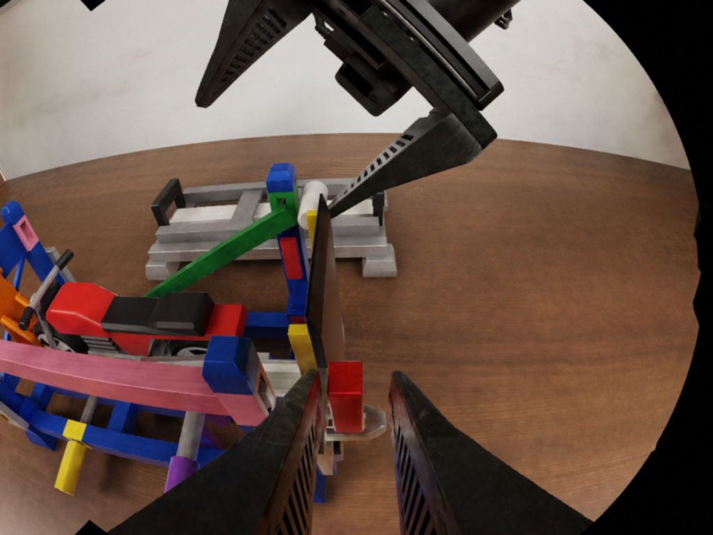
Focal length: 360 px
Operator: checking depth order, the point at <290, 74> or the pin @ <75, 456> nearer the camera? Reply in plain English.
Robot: The pin @ <75, 456> is closest.
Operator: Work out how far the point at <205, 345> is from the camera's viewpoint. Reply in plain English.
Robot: 6.3 inches from the camera.
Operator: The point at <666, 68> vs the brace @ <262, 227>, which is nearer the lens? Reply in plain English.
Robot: The point at <666, 68> is the nearer one.
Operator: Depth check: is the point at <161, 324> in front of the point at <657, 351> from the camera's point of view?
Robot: yes
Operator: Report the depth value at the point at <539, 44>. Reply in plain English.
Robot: The depth is 16.2 inches.
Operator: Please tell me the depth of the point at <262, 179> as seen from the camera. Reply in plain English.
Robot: I'd say 16.8 inches.
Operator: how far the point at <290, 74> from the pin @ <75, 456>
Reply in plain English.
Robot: I'd say 20.2 inches.
